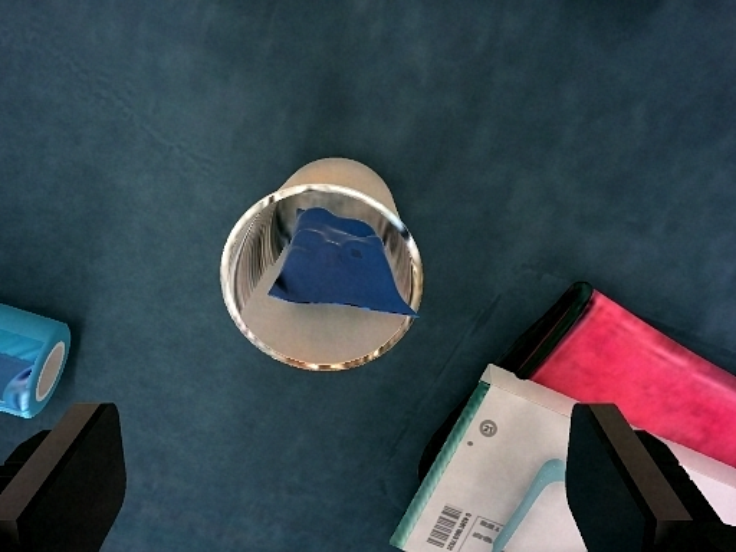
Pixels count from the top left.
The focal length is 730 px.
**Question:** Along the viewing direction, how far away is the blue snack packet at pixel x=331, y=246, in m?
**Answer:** 0.283 meters.

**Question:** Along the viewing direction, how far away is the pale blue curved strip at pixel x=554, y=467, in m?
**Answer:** 0.354 meters.

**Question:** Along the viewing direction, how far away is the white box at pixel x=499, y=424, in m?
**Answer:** 0.357 meters.

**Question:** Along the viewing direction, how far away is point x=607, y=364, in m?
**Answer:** 0.363 meters.

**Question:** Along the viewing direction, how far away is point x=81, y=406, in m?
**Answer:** 0.132 meters.

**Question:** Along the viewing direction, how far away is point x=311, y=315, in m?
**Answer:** 0.322 meters.

